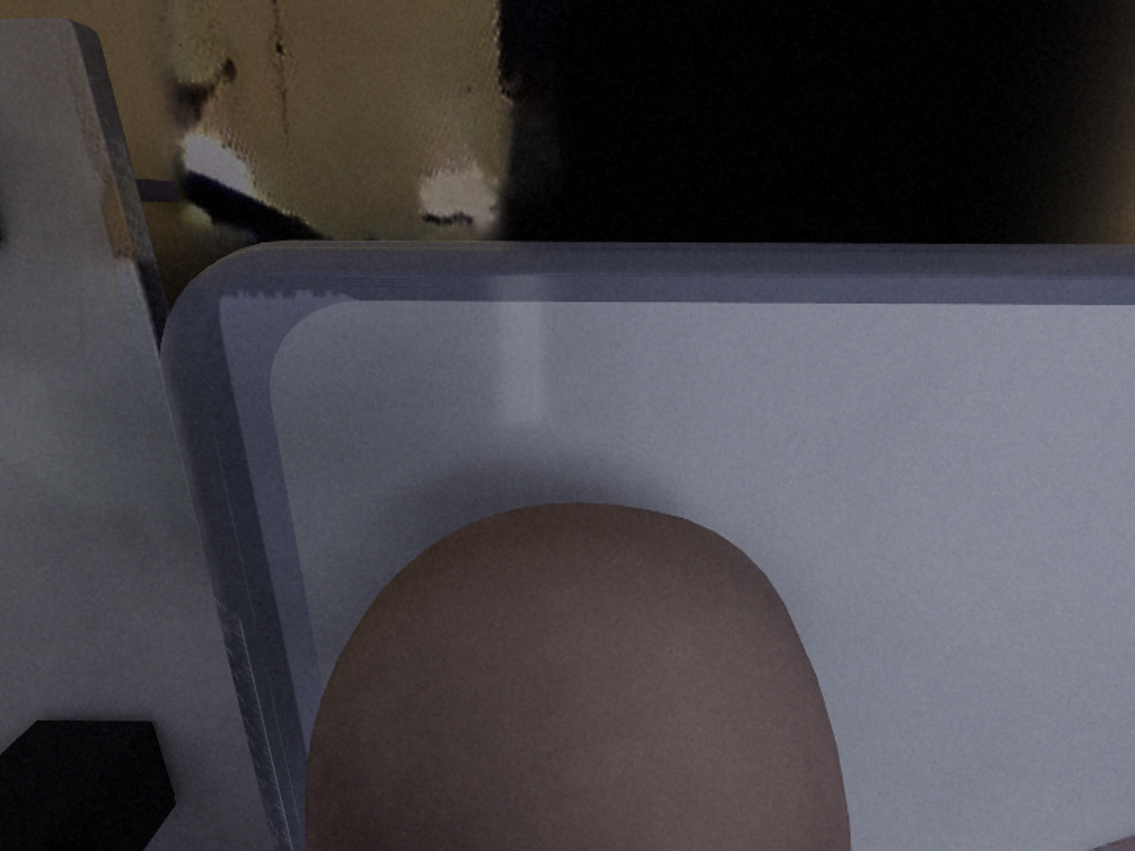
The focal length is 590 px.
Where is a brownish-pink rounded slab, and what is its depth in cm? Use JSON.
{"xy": [640, 809], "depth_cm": 8.6}
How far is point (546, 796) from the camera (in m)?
0.088
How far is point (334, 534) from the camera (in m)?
0.177
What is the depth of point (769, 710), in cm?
9.1
